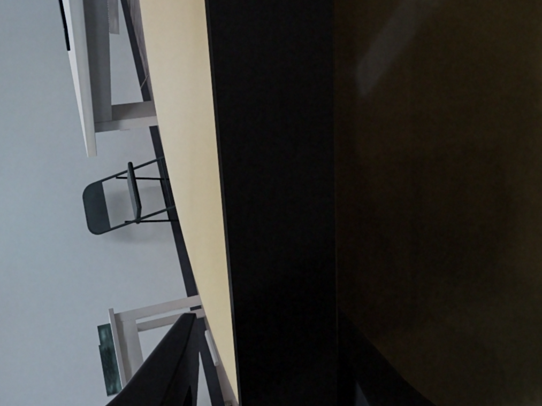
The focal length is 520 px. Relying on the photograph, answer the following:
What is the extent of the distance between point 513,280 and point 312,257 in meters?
0.065

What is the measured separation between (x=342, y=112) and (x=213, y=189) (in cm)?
19.0

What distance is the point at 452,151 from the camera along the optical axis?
126 mm

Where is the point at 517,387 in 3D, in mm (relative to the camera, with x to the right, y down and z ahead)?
(55, 41, 119)

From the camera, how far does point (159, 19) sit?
426 mm

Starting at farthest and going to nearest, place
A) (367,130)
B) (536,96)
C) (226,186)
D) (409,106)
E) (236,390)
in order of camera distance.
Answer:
(236,390) → (367,130) → (409,106) → (536,96) → (226,186)

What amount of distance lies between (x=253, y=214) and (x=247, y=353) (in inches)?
0.84

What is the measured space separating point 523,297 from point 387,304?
0.185ft

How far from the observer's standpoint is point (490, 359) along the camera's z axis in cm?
12.6

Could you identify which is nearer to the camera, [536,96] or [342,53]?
[536,96]

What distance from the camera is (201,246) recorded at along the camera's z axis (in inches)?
16.40

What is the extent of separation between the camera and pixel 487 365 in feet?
0.417

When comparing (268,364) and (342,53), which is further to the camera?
(342,53)

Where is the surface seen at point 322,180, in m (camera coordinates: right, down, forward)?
(0.007, -0.003, 0.067)

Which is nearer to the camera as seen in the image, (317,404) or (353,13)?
(317,404)

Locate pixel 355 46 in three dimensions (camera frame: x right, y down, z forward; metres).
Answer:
(0.025, -0.047, 0.157)

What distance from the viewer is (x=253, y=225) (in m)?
0.069

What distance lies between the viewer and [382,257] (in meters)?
0.163

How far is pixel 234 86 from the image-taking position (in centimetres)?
6.3

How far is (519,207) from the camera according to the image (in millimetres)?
110

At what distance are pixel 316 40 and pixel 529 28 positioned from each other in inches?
2.33

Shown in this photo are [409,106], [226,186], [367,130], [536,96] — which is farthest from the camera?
[367,130]

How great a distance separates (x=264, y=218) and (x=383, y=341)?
0.117 meters
